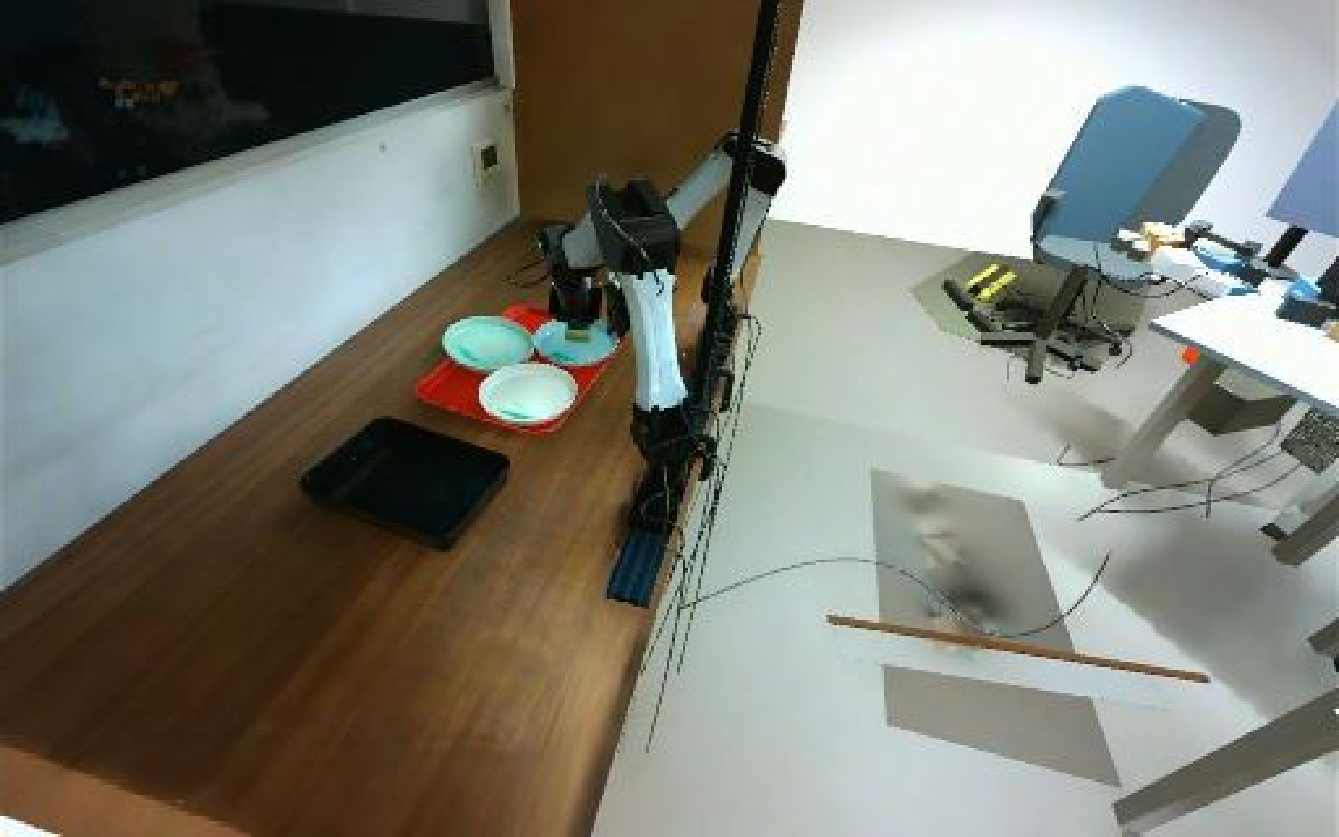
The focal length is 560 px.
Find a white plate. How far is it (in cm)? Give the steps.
Pixel: (508, 398)
Edge pixels: (479, 394), (574, 394)
Apparent size = 574 - 479 = 95 px
Real size: about 18.3 cm
Distance from the camera = focal length * real size / apparent size = 560 * 18.3 / 95 = 107.9 cm
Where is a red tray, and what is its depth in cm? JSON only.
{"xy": [435, 391], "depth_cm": 109.3}
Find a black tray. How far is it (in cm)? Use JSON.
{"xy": [453, 487], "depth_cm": 89.7}
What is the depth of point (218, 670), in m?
0.66
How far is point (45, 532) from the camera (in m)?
0.75
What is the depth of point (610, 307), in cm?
123.0
